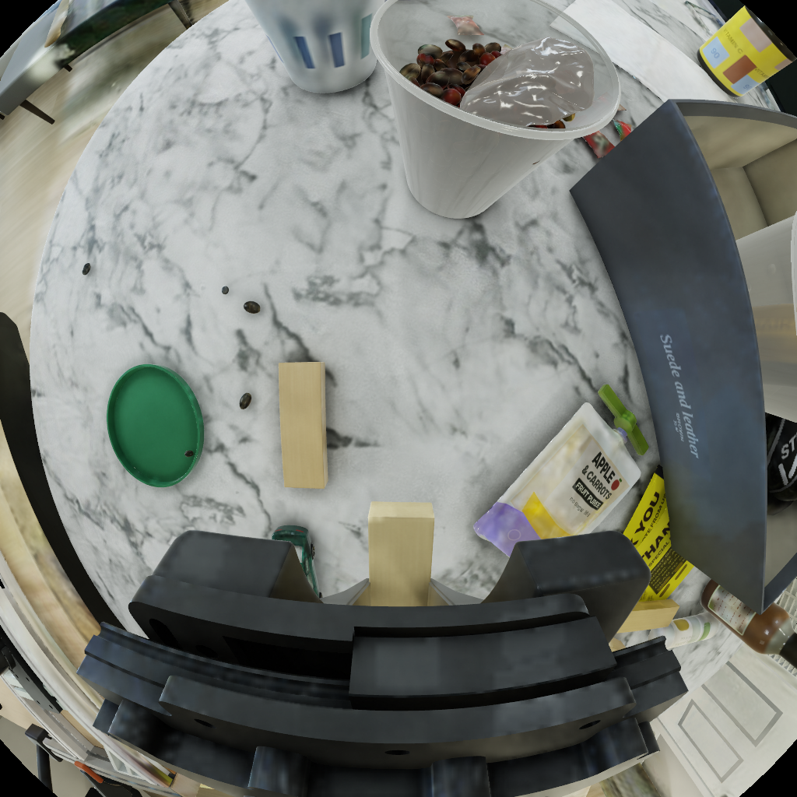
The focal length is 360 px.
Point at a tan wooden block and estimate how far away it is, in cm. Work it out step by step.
Pixel: (300, 406)
Endpoints: (301, 361), (304, 487)
Span in the image = √((304 − 301)² + (487 − 361)²) = 126 px
Physical span ≈ 7.4 cm
Depth = focal length × physical span / span in the image = 360 × 7.4 / 126 = 21.1 cm
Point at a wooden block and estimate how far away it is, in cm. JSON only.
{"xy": [401, 534], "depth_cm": 13.1}
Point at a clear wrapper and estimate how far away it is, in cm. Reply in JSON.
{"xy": [518, 98], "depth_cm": 9.7}
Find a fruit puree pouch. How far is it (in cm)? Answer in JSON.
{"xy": [526, 510], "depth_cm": 20.1}
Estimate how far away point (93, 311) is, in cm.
20.4
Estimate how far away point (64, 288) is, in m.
0.200
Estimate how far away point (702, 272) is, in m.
0.122
